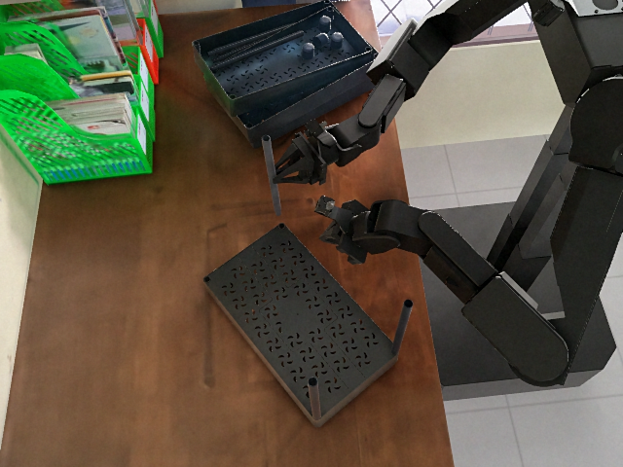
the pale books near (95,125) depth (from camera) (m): 1.38
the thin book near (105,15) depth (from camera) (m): 1.43
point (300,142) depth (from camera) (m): 1.25
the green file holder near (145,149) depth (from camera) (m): 1.50
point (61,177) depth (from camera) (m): 1.52
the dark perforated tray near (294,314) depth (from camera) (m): 1.30
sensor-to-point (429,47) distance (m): 1.38
